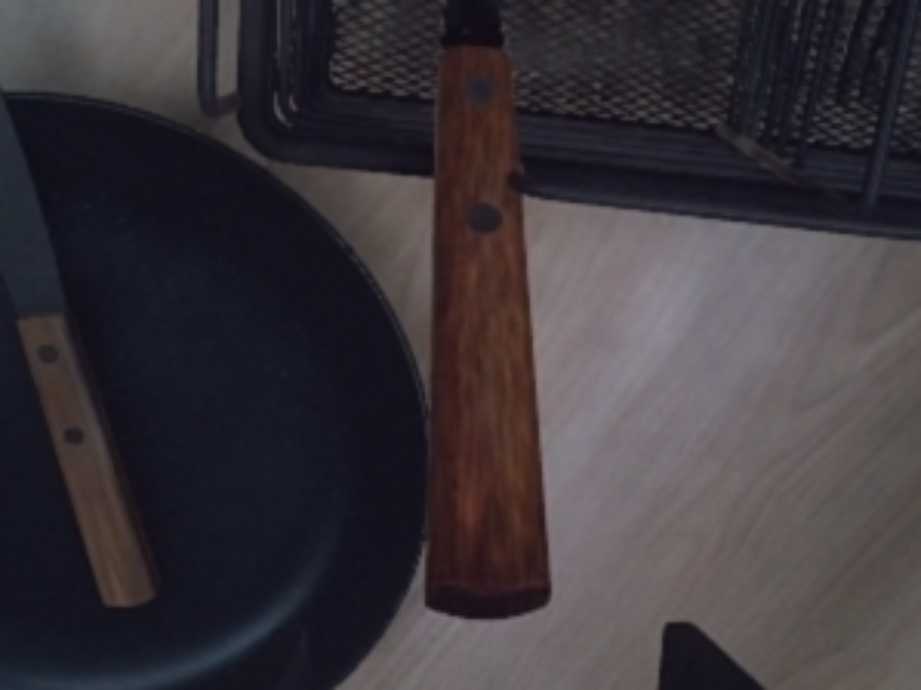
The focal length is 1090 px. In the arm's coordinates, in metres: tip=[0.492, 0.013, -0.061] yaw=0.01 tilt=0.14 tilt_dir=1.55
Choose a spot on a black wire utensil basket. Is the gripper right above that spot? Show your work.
Black wire utensil basket: pixel (688, 183)
Spot straight below the gripper: (482, 531)
Gap right in the image ≈ 0.036 m
Gap up in the image ≈ 0.036 m
Image right, in the arm's axes = (cos(yaw), sin(yaw)) = (cos(0.01), sin(0.01)) = (1.000, 0.010)
Image up, in the arm's axes = (-sin(yaw), cos(yaw)) = (-0.010, 1.000)
Move = gap right · image right + gap up · image up = 0.036 · (1.000, 0.010) + 0.036 · (-0.010, 1.000) = (0.036, 0.036) m
Goal = tip + move = (0.492, 0.013) + (0.036, 0.036) = (0.528, 0.049) m
Distance to move = √(0.036² + 0.036²) = 0.051 m
Lined up (within 0.02 m)? 0.051 ≥ 0.02, so no
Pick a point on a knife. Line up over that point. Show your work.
Knife: pixel (100, 506)
Spot straight below the gripper: (482, 531)
Gap right in the image ≈ -0.112 m
Gap up in the image ≈ -0.079 m (as if seen from straight overhead; perspective puts the point's pixel above the landing spot)
Image right, in the arm's axes = (cos(yaw), sin(yaw)) = (cos(0.01), sin(0.01)) = (1.000, 0.010)
Image up, in the arm's axes = (-sin(yaw), cos(yaw)) = (-0.010, 1.000)
Move = gap right · image right + gap up · image up = -0.112 · (1.000, 0.010) + (-0.079) · (-0.010, 1.000) = (-0.111, -0.080) m
Goal = tip + move = (0.492, 0.013) + (-0.111, -0.080) = (0.381, -0.067) m
Distance to move = √((-0.111)² + (-0.080)²) = 0.137 m
Already lined up (within 0.02 m)? 0.137 ≥ 0.02, so no
